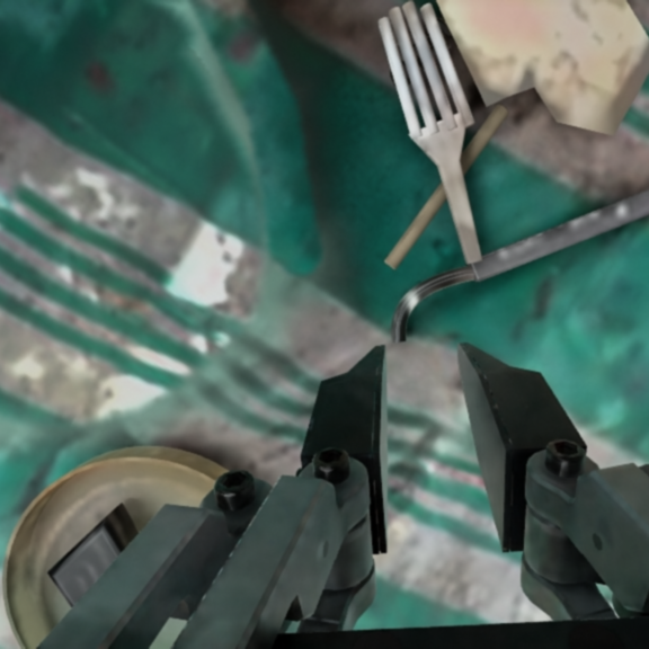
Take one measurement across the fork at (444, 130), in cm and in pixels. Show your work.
Real size ≈ 2.2 cm
Endpoints: (415, 141), (474, 120)
Size in the image = √((474 − 415)² + (141 − 120)²) = 63 px
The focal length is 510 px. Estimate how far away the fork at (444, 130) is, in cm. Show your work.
Depth = focal length × real size / size in the image = 510 × 2.2 / 63 = 17.8 cm
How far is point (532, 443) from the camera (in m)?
0.080
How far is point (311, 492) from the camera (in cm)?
5.8
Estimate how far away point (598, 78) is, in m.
0.188
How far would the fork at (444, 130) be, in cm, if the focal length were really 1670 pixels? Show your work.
Depth = focal length × real size / size in the image = 1670 × 2.2 / 63 = 58.3 cm
